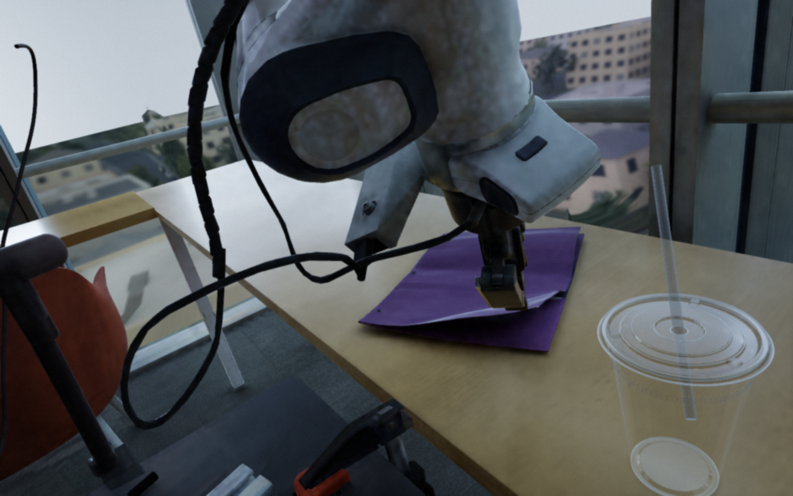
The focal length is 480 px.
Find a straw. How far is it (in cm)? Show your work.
Position in the image: (671, 273)
Edge pixels: (655, 164), (679, 334)
Apparent size = sqrt((679 - 655)^2 + (334 - 164)^2) = 172 px
Physical size: about 11.3 cm
Distance from the camera = focal length * physical size / apparent size = 480 * 11.3 / 172 = 31.5 cm
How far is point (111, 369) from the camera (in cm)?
125.0
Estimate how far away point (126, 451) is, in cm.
48.7
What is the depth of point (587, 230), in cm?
76.0
